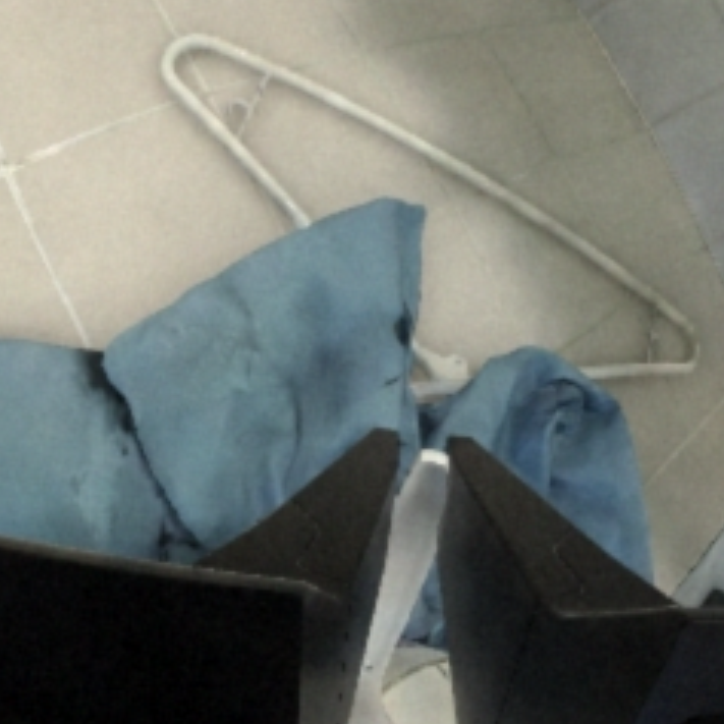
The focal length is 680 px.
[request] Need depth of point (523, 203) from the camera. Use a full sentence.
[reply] From the viewpoint of this photo, point (523, 203) is 41.3cm away.
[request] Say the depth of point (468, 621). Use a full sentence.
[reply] Point (468, 621) has a depth from the camera of 8.0cm.
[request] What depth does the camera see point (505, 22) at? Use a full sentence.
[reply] The distance between the camera and point (505, 22) comes out to 46.1cm.
